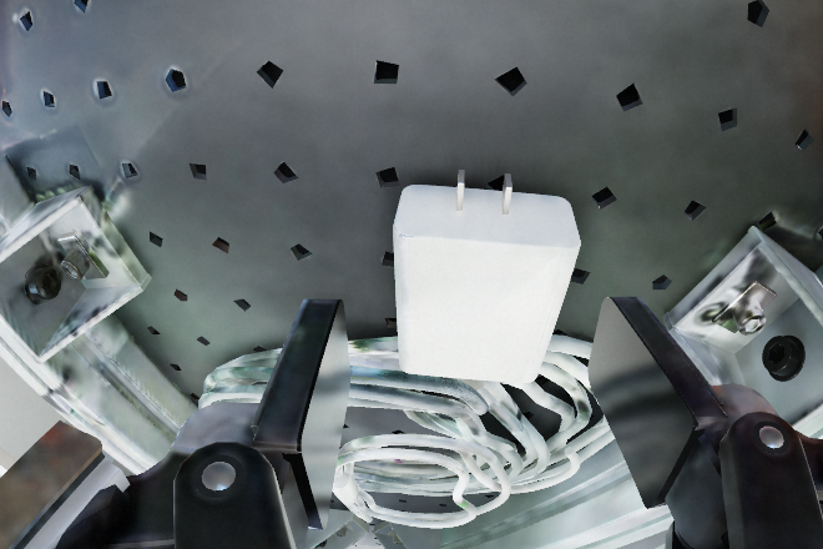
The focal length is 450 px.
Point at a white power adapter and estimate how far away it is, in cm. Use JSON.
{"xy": [511, 252], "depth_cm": 8.6}
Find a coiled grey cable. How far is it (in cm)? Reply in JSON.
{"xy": [478, 451], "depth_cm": 13.1}
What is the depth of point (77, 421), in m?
0.145
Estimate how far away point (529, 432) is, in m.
0.156
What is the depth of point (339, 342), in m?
0.079
